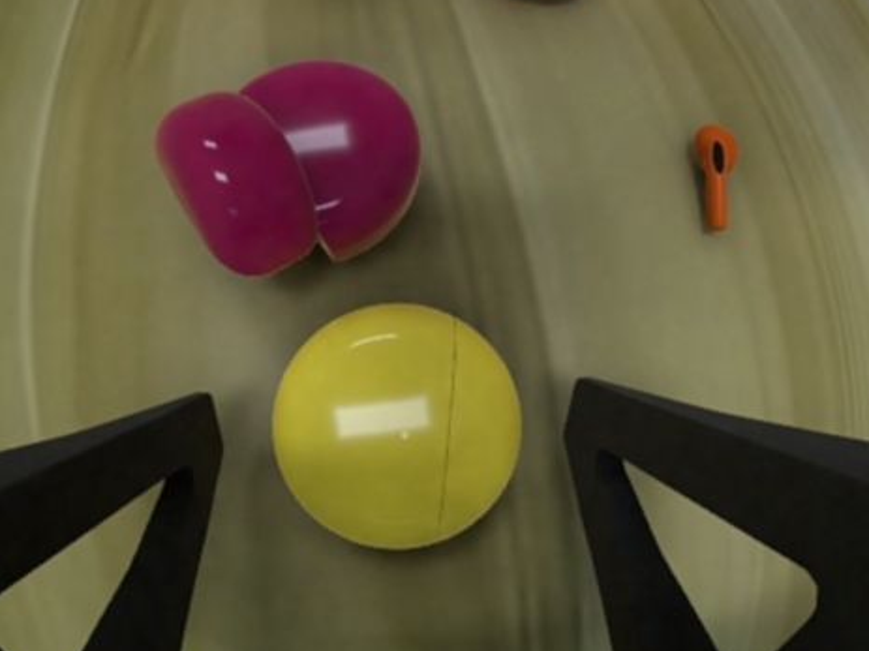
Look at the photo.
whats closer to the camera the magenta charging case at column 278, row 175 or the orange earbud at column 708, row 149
the magenta charging case
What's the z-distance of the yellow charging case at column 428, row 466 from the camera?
7.7cm
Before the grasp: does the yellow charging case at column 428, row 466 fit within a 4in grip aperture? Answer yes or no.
yes
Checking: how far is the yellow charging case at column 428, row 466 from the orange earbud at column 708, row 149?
11.2cm
